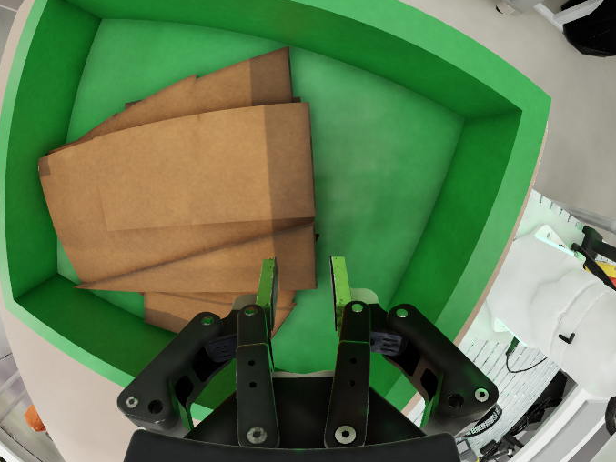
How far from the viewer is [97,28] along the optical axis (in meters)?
0.158

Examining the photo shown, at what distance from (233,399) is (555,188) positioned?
5.433 feet

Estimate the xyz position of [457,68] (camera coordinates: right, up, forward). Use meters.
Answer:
(0.077, 0.083, 0.116)

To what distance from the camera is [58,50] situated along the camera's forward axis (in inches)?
5.11

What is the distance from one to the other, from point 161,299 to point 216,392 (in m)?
0.090

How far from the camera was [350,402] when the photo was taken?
7.5 cm

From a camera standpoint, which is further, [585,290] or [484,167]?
[585,290]

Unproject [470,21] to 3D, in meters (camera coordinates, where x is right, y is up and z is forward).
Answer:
(0.728, 0.916, 0.876)

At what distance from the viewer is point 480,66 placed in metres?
0.114

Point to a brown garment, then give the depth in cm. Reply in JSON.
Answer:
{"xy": [180, 217], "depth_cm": 17.5}

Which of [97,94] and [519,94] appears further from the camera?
[97,94]

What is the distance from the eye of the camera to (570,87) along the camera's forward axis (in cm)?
92.4

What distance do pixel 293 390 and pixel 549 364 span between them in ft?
2.334

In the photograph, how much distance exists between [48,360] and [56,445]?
0.428m

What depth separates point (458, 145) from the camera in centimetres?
18.9

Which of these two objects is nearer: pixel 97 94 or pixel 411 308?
pixel 411 308

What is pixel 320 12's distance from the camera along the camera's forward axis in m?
0.112

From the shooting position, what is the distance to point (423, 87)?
0.165 metres
